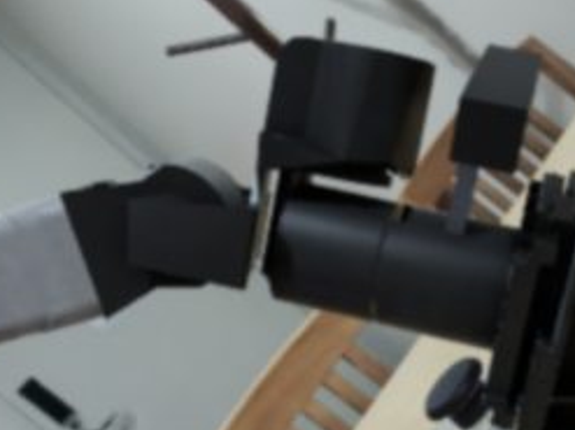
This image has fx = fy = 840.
how far away is the surface at (343, 331) from the camera in this shot
(a) 28.1 inches
(b) 66.7 inches
(c) 18.3 inches
(d) 43.3 inches
Answer: d
How far is it from the surface at (529, 338) over to the surface at (33, 224)?
(a) 8.8 inches
(b) 12.6 inches
Answer: a
how far the surface at (322, 142) from the surface at (343, 331)
(a) 14.6 inches
(b) 7.1 inches
(c) 30.0 inches
Answer: c
From the camera, how far is the surface at (501, 345)?
(a) 13.4 inches
(b) 36.0 inches
(c) 22.0 inches
(d) 59.0 inches
Answer: a
What's the z-distance of the surface at (161, 182) from the camera?
(a) 14.2 inches
(b) 27.3 inches
Answer: a
How far away does the surface at (33, 224) sit from the point where this was shot?
(a) 14.4 inches
(b) 30.3 inches
Answer: a
